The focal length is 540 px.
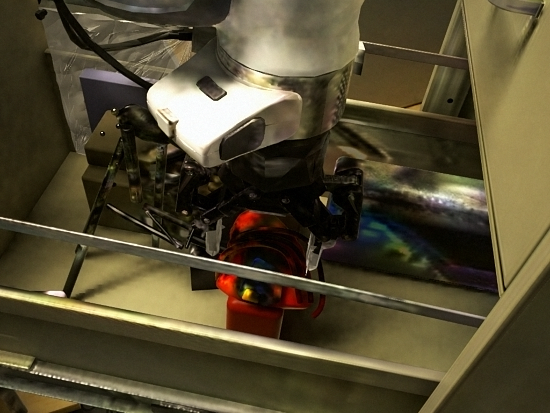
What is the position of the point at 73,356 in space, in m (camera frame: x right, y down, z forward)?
(-0.184, 0.136, 0.489)

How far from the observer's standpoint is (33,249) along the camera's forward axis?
0.638 metres

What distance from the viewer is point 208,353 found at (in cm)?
44.0

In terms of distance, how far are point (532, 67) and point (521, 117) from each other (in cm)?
2.9

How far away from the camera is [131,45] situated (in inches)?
16.17

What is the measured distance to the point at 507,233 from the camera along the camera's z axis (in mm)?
300

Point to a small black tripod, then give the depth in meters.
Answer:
(137, 124), 0.478 meters

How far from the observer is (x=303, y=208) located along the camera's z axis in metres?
0.421

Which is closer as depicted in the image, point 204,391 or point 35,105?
point 204,391

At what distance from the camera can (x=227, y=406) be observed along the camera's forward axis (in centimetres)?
49.6

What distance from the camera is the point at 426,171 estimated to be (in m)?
0.623

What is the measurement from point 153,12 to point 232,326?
339 millimetres

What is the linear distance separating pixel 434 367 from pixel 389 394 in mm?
161

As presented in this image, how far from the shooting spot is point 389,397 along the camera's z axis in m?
0.441

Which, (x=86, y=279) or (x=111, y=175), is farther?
(x=86, y=279)

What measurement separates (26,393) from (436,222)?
4.286 ft

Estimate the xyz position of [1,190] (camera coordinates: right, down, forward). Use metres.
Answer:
(-0.307, -0.018, 0.604)

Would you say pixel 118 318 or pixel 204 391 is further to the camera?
pixel 204 391
